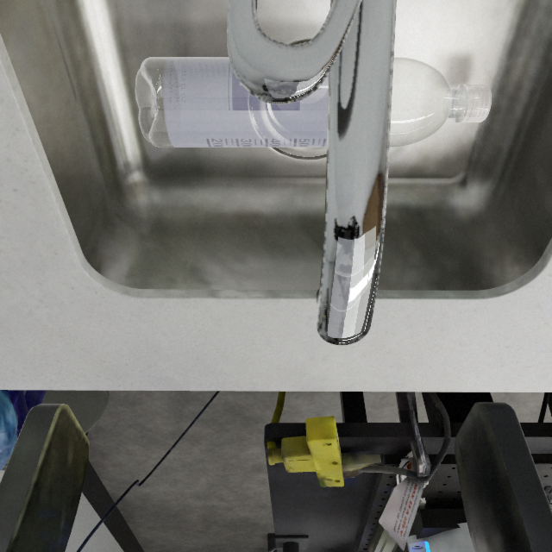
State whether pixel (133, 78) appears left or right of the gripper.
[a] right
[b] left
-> [b] left
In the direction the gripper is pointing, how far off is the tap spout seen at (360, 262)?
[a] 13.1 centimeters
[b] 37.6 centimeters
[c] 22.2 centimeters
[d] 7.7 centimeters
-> [d] 7.7 centimeters
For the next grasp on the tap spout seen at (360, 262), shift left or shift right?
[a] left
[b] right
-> [b] right
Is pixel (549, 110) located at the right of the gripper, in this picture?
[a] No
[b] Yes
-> [b] Yes
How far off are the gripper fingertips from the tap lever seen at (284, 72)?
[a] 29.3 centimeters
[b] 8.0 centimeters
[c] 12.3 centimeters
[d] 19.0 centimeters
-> [b] 8.0 centimeters
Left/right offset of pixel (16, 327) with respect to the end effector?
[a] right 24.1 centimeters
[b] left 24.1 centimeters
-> [b] left 24.1 centimeters
